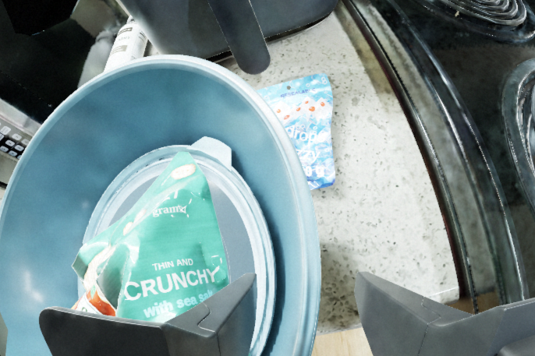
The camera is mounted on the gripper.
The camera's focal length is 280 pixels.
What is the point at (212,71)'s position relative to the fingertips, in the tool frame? Left 4.9 cm, then up 9.8 cm, then forward 5.7 cm
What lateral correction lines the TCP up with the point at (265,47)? Left 2.4 cm
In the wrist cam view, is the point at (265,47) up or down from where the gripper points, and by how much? Up 15.0 cm
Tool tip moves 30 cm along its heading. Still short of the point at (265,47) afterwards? No
